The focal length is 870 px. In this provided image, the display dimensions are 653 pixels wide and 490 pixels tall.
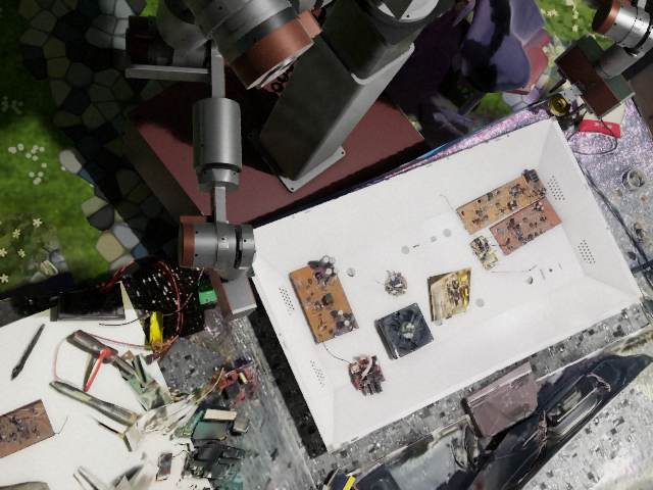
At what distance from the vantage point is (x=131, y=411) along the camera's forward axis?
148.6cm

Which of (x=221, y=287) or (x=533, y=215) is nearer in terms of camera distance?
(x=221, y=287)

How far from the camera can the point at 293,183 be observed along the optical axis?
2.073 meters

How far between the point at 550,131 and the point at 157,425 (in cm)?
98.1

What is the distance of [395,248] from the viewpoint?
1.698 metres

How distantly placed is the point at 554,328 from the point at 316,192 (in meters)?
0.677

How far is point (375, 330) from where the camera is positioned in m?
1.647

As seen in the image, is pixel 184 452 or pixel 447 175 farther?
pixel 447 175

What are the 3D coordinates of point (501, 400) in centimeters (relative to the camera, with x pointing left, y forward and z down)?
(-33.3, 165.8, 29.6)

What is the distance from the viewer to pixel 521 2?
2207 millimetres

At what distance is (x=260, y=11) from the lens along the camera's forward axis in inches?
36.94

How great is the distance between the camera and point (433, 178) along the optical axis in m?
1.716

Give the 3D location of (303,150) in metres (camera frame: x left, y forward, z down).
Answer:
(0.050, 1.910, -0.207)

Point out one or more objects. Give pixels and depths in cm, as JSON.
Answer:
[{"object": "white flat sheet", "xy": [106, 455], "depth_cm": 147.4}, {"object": "brown circuit board", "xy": [320, 299], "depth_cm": 162.5}, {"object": "reddish-brown circuit board", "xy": [514, 229], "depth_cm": 177.0}, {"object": "white rectangular panel", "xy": [526, 324], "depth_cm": 170.7}]

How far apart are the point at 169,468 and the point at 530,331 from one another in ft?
2.387

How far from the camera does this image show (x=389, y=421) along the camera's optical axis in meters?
1.565

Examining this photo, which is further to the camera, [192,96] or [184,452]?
[192,96]

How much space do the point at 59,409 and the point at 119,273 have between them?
0.251 meters
